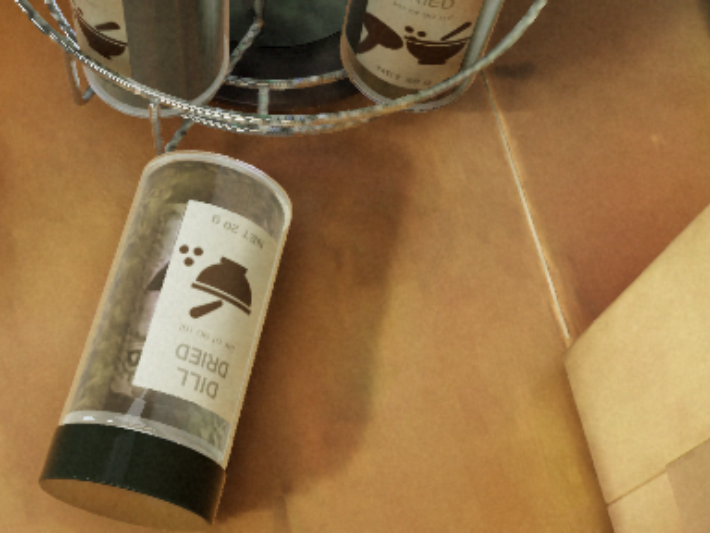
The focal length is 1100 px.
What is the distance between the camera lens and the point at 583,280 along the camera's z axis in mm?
333

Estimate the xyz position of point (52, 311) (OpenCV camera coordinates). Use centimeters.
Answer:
(-8.5, 1.3, 31.1)

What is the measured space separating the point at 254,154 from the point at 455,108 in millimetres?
67

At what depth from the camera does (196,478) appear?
0.850 feet

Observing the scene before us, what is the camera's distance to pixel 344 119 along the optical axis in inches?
11.42

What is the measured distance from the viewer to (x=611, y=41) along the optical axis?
372mm

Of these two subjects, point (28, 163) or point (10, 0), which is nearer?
point (28, 163)

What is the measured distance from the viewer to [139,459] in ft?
0.827

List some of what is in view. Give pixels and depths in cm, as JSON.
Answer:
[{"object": "small shaker", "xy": [165, 359], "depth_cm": 26.3}, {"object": "wire spice rack", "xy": [285, 34], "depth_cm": 34.7}]

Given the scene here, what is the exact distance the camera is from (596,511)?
305 mm

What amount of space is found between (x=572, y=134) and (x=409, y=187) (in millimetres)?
58

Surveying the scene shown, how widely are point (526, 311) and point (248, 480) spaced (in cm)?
9.6

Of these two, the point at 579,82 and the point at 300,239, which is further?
the point at 579,82

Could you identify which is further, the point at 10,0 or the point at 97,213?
the point at 10,0

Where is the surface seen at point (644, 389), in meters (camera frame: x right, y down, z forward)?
(0.072, 0.031, 0.274)

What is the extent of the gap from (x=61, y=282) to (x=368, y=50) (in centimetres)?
10.9

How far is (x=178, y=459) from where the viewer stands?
0.256 metres

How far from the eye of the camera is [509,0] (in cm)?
37.4
